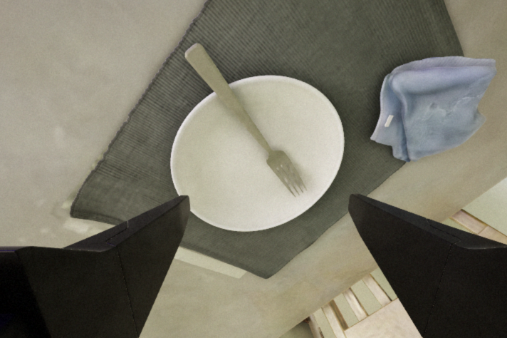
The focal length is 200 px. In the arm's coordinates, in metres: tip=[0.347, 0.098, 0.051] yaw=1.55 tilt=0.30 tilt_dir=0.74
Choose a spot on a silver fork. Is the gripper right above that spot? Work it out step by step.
Silver fork: at (199, 60)
Where the gripper would land: (237, 126)
Error right in the image ≈ -0.029 m
Error up in the image ≈ 0.066 m
Image right, in the arm's axes = (cos(yaw), sin(yaw)) = (cos(1.55), sin(1.55)) = (0.021, 1.000)
Image up, in the arm's axes = (-sin(yaw), cos(yaw)) = (-1.000, 0.021)
Move = error right × image right + error up × image up = -0.029 × (0.021, 1.000) + 0.066 × (-1.000, 0.021) = (-0.067, -0.028) m
Target = tip + move = (0.347, 0.098) + (-0.067, -0.028) = (0.280, 0.070) m
Distance to move = √((-0.067)² + (-0.028)²) = 0.073 m
Lined up (within 0.02 m)? 0.073 ≥ 0.02, so no
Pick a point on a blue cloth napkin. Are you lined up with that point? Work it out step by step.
Blue cloth napkin: at (414, 127)
Where the gripper would land: (237, 126)
Error right in the image ≈ 0.214 m
Error up in the image ≈ -0.017 m
Image right, in the arm's axes = (cos(yaw), sin(yaw)) = (cos(1.55), sin(1.55)) = (0.021, 1.000)
Image up, in the arm's axes = (-sin(yaw), cos(yaw)) = (-1.000, 0.021)
Move = error right × image right + error up × image up = 0.214 × (0.021, 1.000) + (-0.017) × (-1.000, 0.021) = (0.021, 0.214) m
Target = tip + move = (0.347, 0.098) + (0.021, 0.214) = (0.368, 0.312) m
Distance to move = √(0.021² + 0.214²) = 0.215 m
Lined up (within 0.02 m)? 0.215 ≥ 0.02, so no
